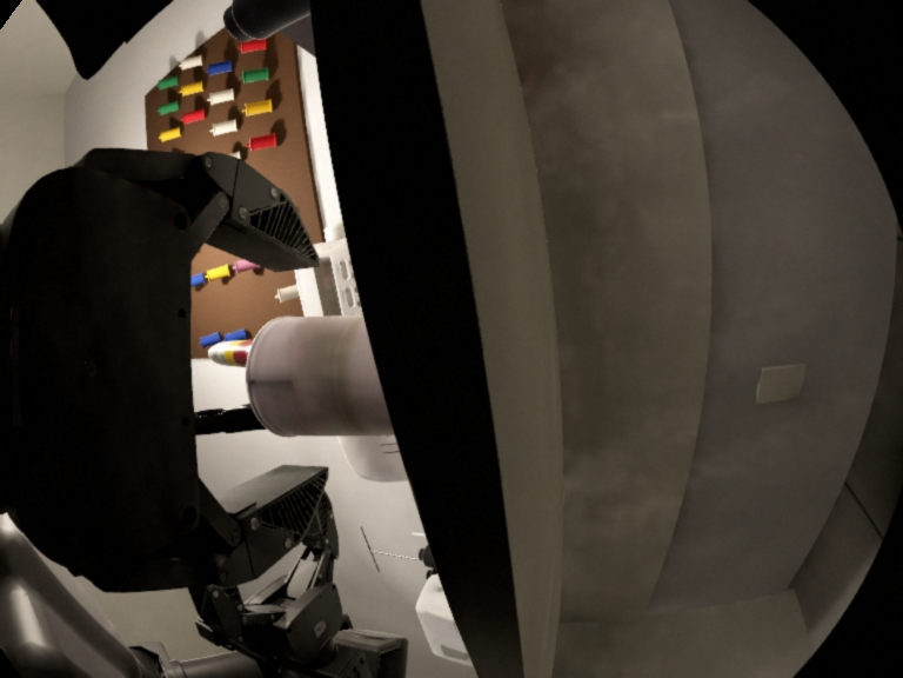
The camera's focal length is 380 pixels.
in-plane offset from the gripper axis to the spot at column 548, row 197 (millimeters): right: 172; up: 231
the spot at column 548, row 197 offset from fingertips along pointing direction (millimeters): 295
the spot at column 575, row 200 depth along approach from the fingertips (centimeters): 29.1
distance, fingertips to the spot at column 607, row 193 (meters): 0.442
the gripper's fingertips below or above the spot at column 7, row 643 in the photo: above
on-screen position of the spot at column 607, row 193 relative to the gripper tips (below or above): above
